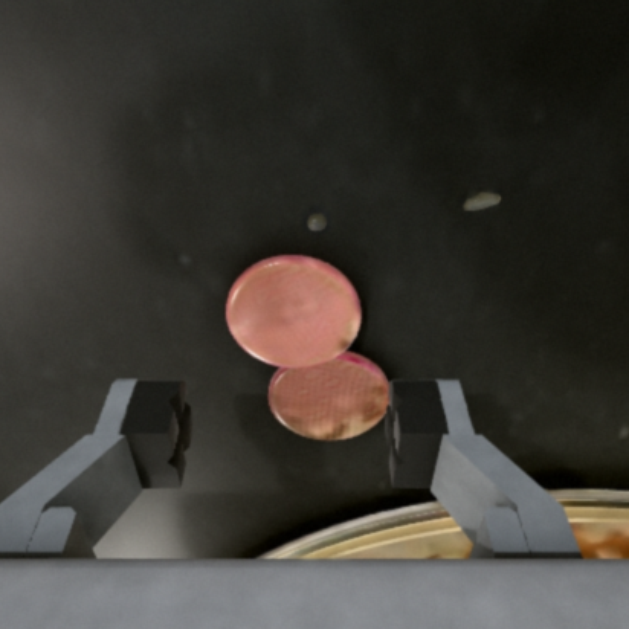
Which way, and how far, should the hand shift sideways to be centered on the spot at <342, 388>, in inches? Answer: Right: 0.5 inches.
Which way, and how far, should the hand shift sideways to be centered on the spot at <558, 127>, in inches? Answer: Right: 2.2 inches.
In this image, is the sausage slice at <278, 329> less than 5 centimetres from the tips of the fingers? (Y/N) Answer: Y.
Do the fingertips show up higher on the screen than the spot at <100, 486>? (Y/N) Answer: Y.
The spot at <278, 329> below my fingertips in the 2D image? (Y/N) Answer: N.
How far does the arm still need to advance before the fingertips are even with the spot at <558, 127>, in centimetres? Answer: ~2.6 centimetres.
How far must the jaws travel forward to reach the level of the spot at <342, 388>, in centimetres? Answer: ~2.1 centimetres.
